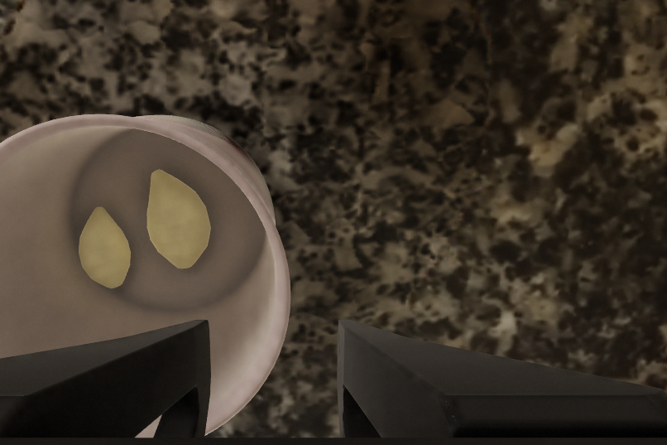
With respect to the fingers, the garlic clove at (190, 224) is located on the left.
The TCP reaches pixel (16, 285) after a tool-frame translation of 0.089 m left, 0.023 m down and 0.087 m forward.
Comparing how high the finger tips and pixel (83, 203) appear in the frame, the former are lower.
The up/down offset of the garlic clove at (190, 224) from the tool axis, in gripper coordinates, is 0.011 m down.
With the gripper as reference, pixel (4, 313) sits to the left.
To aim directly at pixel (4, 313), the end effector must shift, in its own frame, down.
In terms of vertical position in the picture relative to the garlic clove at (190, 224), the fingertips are further down.
